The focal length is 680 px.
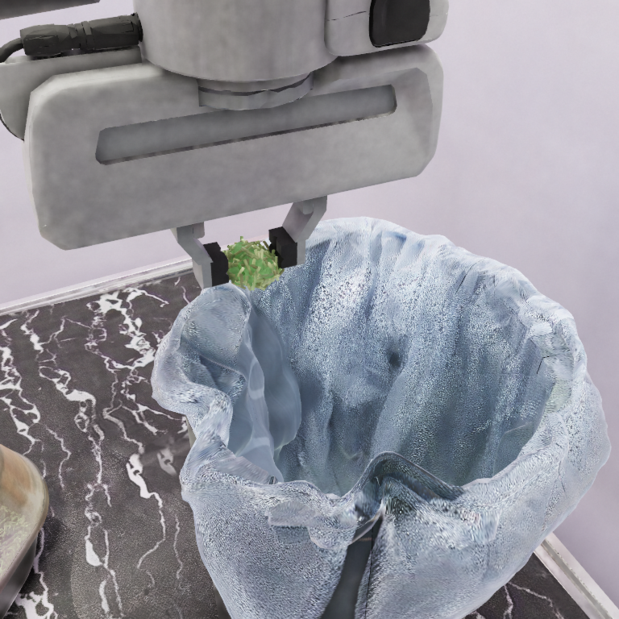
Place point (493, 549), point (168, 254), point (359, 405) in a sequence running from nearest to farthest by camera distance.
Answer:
point (493, 549)
point (359, 405)
point (168, 254)

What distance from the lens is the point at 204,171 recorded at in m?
0.306

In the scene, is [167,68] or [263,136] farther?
[263,136]

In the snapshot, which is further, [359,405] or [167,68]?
[359,405]

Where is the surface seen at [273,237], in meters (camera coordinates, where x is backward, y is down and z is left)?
(-0.370, -0.039, 0.019)

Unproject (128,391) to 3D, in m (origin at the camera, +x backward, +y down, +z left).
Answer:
(-0.723, 0.087, 0.192)

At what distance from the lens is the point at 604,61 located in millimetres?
475

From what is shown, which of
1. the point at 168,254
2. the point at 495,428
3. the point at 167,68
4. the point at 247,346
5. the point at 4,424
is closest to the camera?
the point at 167,68

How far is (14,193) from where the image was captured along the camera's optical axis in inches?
30.53

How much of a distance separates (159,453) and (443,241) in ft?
1.174

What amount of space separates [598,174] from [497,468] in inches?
9.42

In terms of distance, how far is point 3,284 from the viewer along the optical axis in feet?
2.743

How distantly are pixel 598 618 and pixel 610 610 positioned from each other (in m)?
0.014

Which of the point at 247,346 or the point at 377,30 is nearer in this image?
the point at 377,30

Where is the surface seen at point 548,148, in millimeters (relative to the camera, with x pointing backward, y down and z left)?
(-545, -129, -191)

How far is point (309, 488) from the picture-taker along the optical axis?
297mm

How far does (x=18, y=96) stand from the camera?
267mm

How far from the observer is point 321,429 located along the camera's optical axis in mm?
521

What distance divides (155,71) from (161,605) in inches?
17.01

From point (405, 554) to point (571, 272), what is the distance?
331mm

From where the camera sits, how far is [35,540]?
1.776 ft

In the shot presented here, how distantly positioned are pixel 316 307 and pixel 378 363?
2.49 inches

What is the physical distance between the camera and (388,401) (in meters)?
0.499
